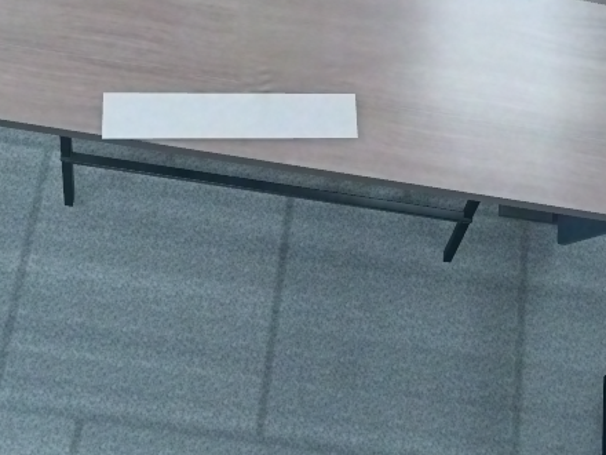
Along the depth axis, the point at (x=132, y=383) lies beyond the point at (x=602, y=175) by 2.4 feet.
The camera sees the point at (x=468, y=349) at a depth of 4.8 feet.
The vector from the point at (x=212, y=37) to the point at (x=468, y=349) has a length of 3.4 feet.
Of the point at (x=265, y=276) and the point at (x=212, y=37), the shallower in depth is the point at (x=212, y=37).
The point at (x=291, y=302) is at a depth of 4.7 feet.
